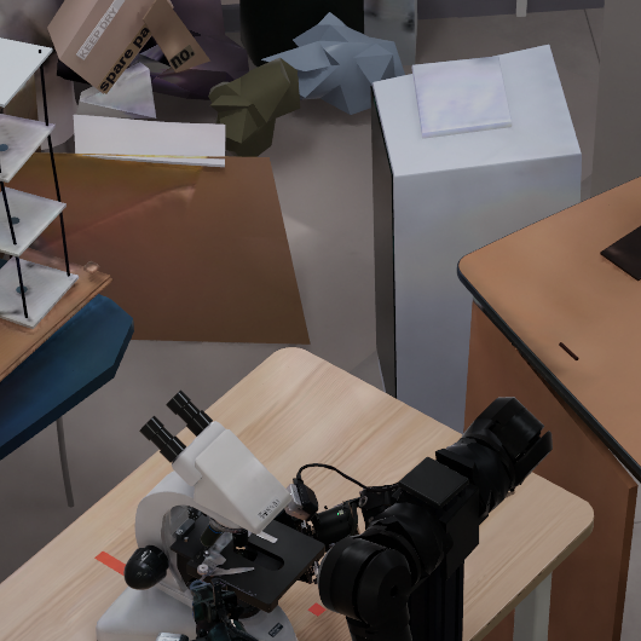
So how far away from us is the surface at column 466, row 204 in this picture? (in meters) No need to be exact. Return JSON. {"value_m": 5.5}
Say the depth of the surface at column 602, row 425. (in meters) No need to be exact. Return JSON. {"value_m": 4.9}
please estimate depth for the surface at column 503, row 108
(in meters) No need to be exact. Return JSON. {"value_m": 5.5}
